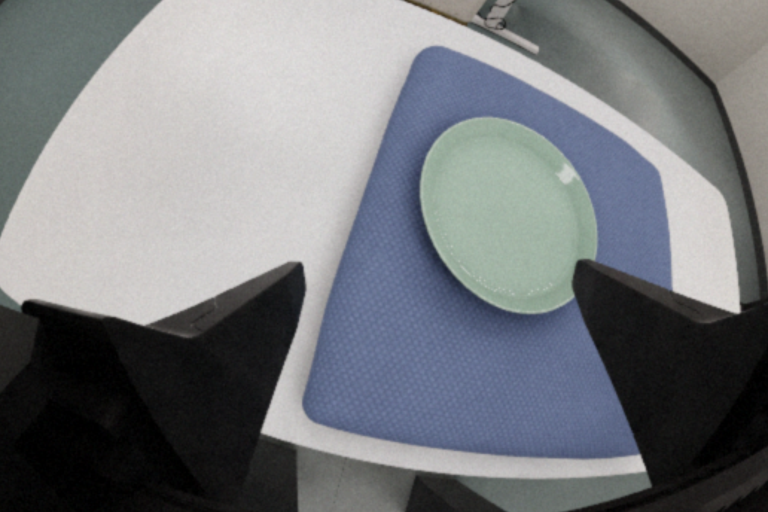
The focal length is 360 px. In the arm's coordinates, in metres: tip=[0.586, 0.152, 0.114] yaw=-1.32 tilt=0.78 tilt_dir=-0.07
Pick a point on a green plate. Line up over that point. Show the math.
Green plate: at (497, 213)
Where the gripper would land: (354, 324)
Gap right in the picture ≈ 0.129 m
Gap up in the picture ≈ 0.106 m
Picture right, in the arm's axes = (cos(yaw), sin(yaw)) = (cos(-1.32), sin(-1.32)) = (0.248, -0.969)
Picture up, in the arm's axes = (-sin(yaw), cos(yaw)) = (0.969, 0.248)
Move = gap right * picture right + gap up * picture up = 0.129 * (0.248, -0.969) + 0.106 * (0.969, 0.248) = (0.135, -0.099) m
New position = tip + move = (0.586, 0.152) + (0.135, -0.099) = (0.721, 0.053) m
Length of the move = sqrt(0.135^2 + (-0.099)^2) = 0.167 m
Lined up already (within 0.02 m)? 0.167 >= 0.02, so no
